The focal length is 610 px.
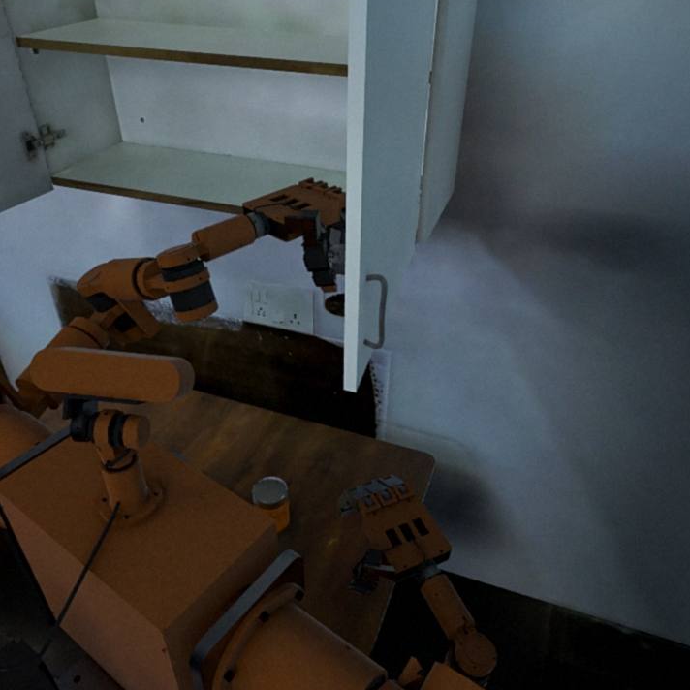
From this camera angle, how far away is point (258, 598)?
2.000ft

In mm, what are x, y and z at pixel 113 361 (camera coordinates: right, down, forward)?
(-226, 17, 593)

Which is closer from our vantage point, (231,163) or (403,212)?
(403,212)

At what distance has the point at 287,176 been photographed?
1.433m

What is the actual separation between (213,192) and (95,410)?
0.830m

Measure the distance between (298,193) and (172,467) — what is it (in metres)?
0.549

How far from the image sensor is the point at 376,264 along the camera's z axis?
0.841 metres

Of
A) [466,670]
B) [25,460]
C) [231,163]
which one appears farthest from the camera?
[231,163]

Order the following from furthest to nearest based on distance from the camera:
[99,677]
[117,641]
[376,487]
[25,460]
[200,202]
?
[200,202], [376,487], [99,677], [25,460], [117,641]

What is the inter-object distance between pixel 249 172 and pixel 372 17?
2.944 ft

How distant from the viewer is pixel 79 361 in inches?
23.51

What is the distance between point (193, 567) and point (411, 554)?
0.535 metres

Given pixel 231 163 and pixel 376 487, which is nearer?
pixel 376 487

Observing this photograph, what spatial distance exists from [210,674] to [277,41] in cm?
114.8

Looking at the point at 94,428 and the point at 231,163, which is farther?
the point at 231,163

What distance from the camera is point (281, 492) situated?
1.407m

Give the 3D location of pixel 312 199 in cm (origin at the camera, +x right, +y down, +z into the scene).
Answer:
(-5.6, -25.0, 104.3)

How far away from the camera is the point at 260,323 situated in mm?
1834

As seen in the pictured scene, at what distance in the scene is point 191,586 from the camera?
59.9 cm

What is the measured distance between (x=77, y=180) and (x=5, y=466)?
2.837 feet

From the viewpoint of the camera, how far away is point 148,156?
153.9 centimetres

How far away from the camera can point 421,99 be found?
3.181 ft

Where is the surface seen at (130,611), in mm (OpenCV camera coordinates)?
(-210, 260, 592)
